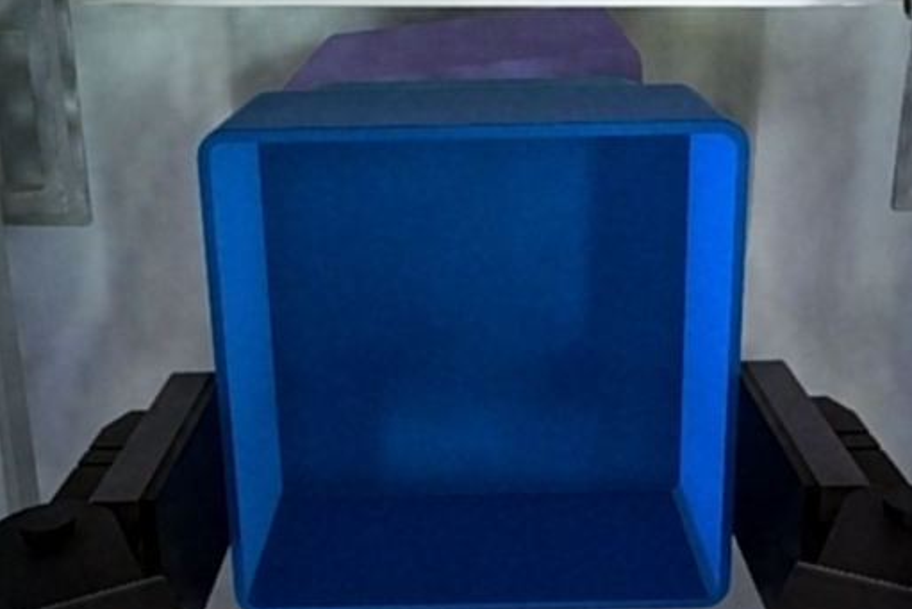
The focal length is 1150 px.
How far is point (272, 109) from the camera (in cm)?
14.8
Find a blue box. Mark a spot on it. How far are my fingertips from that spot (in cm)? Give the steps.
Where the fingertips would meet: at (479, 435), depth ≈ 15.3 cm
Blue box: at (434, 363), depth ≈ 17.4 cm
Forward = object depth − fingertip depth = 17.4 − 15.3 = 2.1 cm
Right of the fingertips ≈ -0.7 cm
Down from the fingertips ≈ -0.7 cm
Distance = √(forward² + right² + down²) = √(2.1² + (-0.7)² + (-0.7)²) = 2.3 cm
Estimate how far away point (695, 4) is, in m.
0.150
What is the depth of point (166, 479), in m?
0.119
